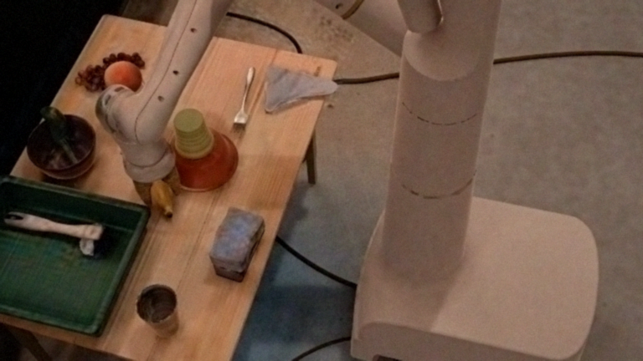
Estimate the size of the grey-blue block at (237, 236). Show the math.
True size ≈ 11.9 cm
Endpoints: (222, 267), (249, 212)
Size in pixels = √((249 - 222)² + (267 - 212)²) = 61 px
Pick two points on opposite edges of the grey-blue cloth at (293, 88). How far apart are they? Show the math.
True size ≈ 16.7 cm
Endpoints: (263, 88), (338, 88)
Size in pixels = 338 - 263 = 75 px
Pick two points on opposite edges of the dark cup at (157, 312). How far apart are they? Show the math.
True size ≈ 7.3 cm
Endpoints: (146, 324), (175, 295)
Size in pixels = √((175 - 146)² + (324 - 295)²) = 41 px
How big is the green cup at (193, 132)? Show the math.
True size ≈ 10.3 cm
Endpoints: (192, 108), (195, 158)
Size in pixels = √((195 - 192)² + (158 - 108)²) = 50 px
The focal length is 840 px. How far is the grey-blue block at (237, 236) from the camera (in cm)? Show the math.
Distance from the camera = focal length · true size / size in pixels = 840 · 11.9 / 61 = 163.9 cm
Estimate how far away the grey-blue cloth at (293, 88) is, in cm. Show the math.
Distance from the camera = focal length · true size / size in pixels = 840 · 16.7 / 75 = 187.0 cm
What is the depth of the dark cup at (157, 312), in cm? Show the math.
Distance from the camera = focal length · true size / size in pixels = 840 · 7.3 / 41 = 149.6 cm
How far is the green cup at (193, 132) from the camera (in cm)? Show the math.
Distance from the camera = focal length · true size / size in pixels = 840 · 10.3 / 50 = 173.0 cm
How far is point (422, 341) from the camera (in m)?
1.793
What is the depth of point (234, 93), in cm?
189.1
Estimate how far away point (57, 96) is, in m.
1.901
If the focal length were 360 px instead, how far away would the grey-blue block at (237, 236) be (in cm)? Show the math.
Distance from the camera = focal length · true size / size in pixels = 360 · 11.9 / 61 = 70.2 cm
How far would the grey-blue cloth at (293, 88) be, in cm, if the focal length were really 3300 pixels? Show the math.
Distance from the camera = focal length · true size / size in pixels = 3300 · 16.7 / 75 = 734.8 cm
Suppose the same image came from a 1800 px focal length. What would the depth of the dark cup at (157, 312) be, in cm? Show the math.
Distance from the camera = focal length · true size / size in pixels = 1800 · 7.3 / 41 = 320.5 cm
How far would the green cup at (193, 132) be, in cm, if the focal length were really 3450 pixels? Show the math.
Distance from the camera = focal length · true size / size in pixels = 3450 · 10.3 / 50 = 710.7 cm
